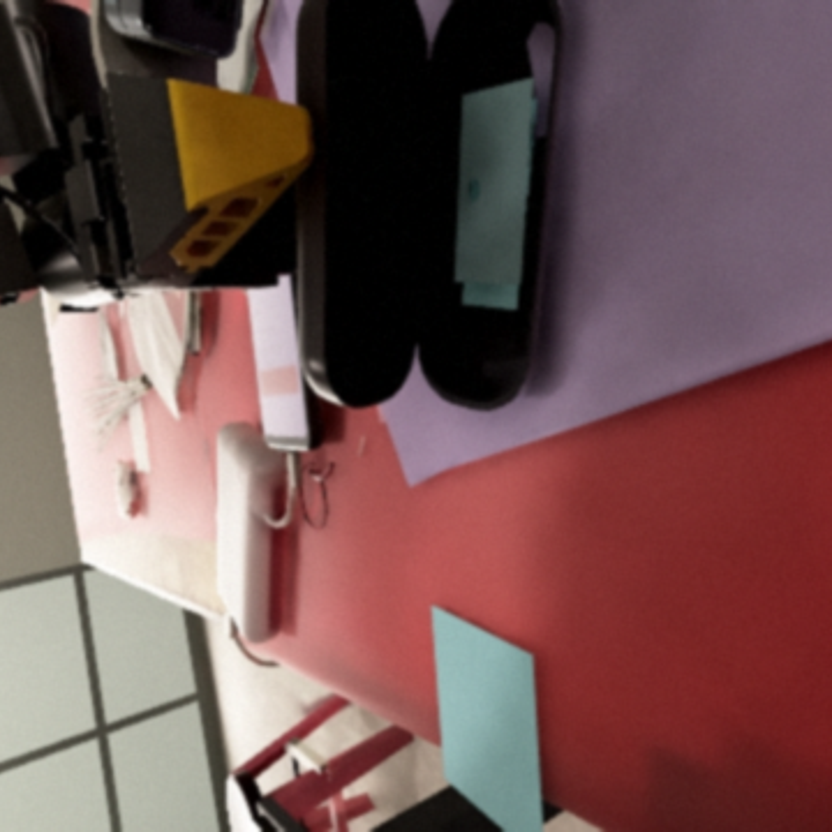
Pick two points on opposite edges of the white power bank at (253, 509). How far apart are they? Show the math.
Real size ≈ 15.8 cm
Edge pixels: (253, 425), (253, 644)
Size in the image = 644 − 425 = 219 px
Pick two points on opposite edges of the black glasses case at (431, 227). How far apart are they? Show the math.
Real size ≈ 11.3 cm
Edge pixels: (431, 50), (431, 387)
Size in the image = 387 − 50 = 337 px
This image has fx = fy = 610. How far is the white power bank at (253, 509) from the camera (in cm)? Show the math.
Distance from the camera = focal length × real size / size in the image = 610 × 15.8 / 219 = 44.0 cm
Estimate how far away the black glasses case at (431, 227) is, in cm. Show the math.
Distance from the camera = focal length × real size / size in the image = 610 × 11.3 / 337 = 20.5 cm
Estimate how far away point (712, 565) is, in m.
0.167
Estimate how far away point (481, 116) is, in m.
0.197
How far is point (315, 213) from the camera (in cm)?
18.0
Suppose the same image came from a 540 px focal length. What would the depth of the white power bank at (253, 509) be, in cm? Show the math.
Distance from the camera = focal length × real size / size in the image = 540 × 15.8 / 219 = 39.0 cm
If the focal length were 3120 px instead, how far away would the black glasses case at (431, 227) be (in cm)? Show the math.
Distance from the camera = focal length × real size / size in the image = 3120 × 11.3 / 337 = 104.6 cm
